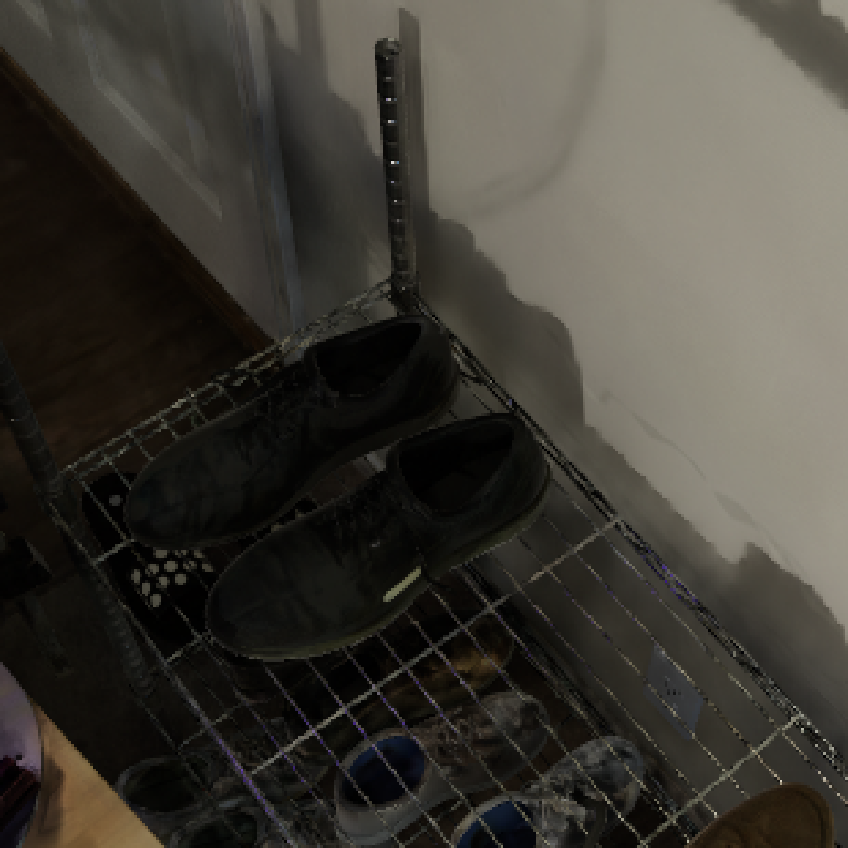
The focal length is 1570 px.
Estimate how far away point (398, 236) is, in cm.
144.0
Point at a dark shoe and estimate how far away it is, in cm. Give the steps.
Pixel: (258, 605)
Endpoints: (237, 653), (538, 438)
Span in pixels = √((538 - 237)² + (653 - 438)²) = 370 px
Physical span ≈ 30.1 cm
Depth = focal length · physical span / span in pixels = 1570 · 30.1 / 370 = 127.7 cm
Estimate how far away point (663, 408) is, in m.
1.319
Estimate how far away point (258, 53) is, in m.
1.550
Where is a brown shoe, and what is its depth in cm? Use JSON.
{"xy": [770, 838], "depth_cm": 117.8}
